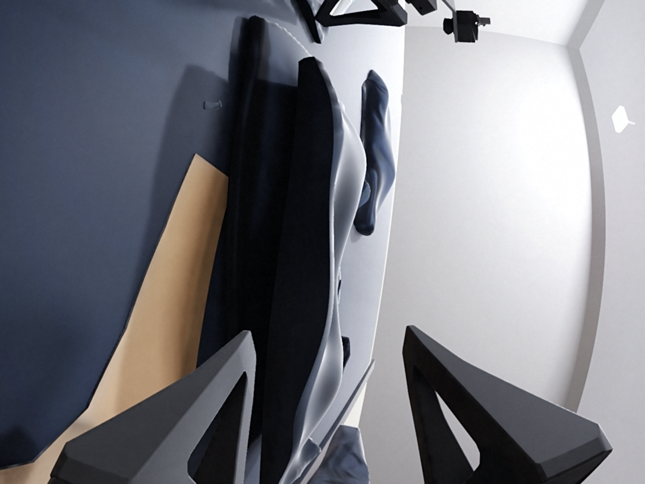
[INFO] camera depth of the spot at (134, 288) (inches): 4.7
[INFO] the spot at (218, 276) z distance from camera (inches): 7.1
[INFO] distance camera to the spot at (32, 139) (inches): 2.6
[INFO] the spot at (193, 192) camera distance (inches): 5.8
